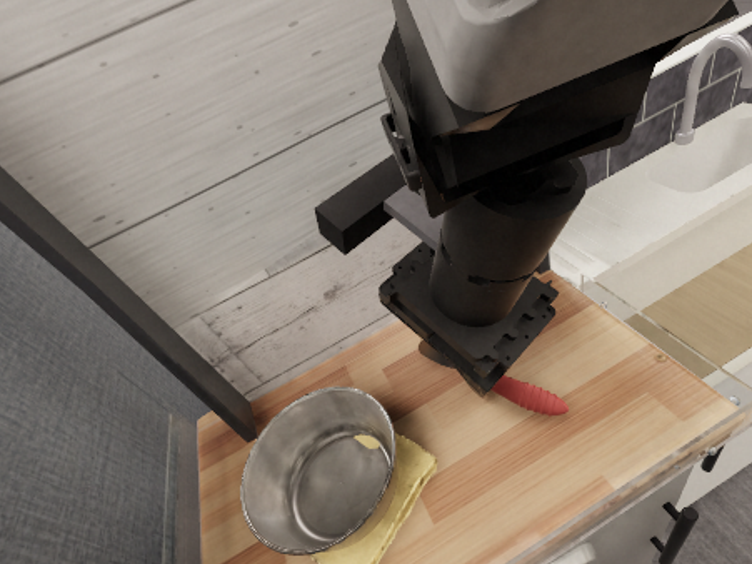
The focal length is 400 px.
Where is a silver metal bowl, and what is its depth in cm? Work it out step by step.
Pixel: (304, 508)
Edge pixels: (319, 389), (319, 552)
Size in the image = 552 − 389 = 163 px
Real size ≈ 12.0 cm
Distance = focal length × real size ÷ size in the image = 400 × 12.0 ÷ 163 = 29.4 cm
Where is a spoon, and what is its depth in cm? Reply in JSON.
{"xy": [542, 399], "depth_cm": 30.7}
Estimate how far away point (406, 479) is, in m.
0.308
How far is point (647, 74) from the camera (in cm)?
11.7
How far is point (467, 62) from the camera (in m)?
0.077
